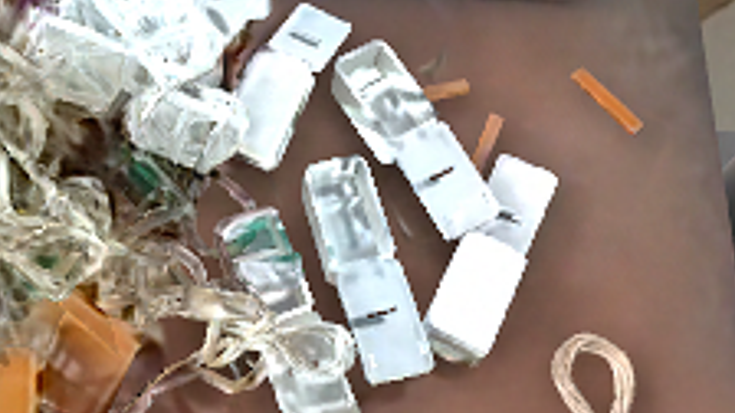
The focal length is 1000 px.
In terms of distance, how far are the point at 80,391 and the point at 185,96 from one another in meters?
0.068

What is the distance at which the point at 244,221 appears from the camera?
229 mm

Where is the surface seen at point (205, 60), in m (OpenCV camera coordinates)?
(-0.037, -0.033, 0.220)

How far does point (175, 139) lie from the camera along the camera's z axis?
0.225 metres

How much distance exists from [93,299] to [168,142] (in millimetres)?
40

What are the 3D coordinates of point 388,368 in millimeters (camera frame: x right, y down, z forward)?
(4, 35, 216)

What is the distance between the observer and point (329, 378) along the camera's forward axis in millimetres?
212

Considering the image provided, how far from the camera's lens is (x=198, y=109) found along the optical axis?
221 millimetres

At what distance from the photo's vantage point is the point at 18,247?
0.190 metres

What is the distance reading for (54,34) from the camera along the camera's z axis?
0.213m

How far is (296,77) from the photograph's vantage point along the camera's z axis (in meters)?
0.236

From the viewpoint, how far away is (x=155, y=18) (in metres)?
0.226
